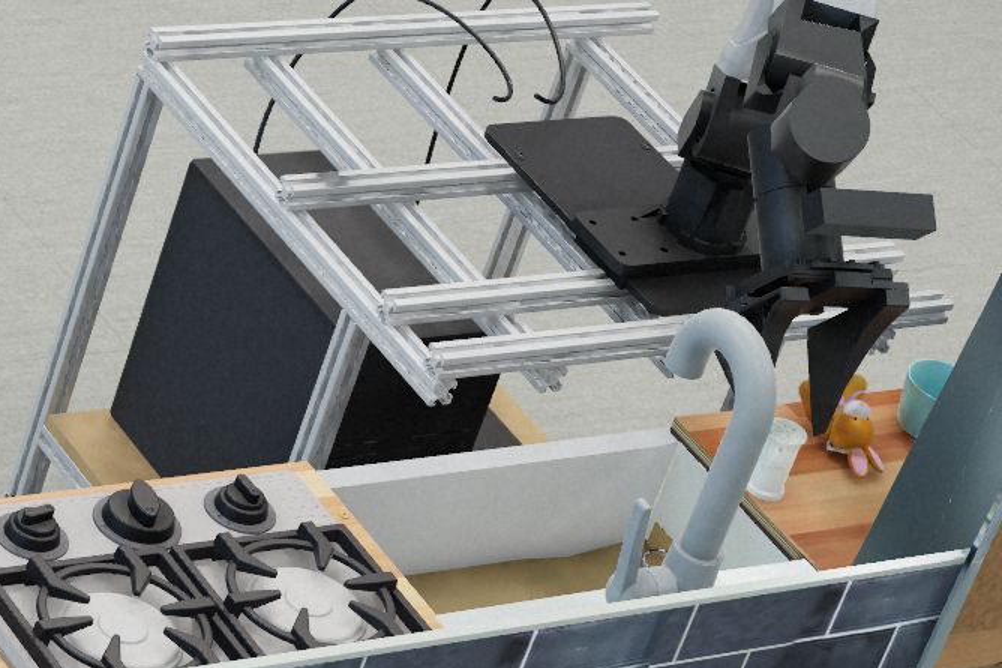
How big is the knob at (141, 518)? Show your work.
True span ≈ 4.6 cm
Opposite edges: (114, 492), (164, 541)
Span in the image = √((164 − 114)² + (541 − 492)²) = 70 px
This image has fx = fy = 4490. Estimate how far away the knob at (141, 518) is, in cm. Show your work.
Depth = focal length × true span ÷ span in the image = 4490 × 4.6 ÷ 70 = 295.1 cm
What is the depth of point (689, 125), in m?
3.299
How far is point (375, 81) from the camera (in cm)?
456.7
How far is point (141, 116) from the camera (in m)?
3.441
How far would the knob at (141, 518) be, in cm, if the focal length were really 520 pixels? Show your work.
Depth = focal length × true span ÷ span in the image = 520 × 4.6 ÷ 70 = 34.2 cm
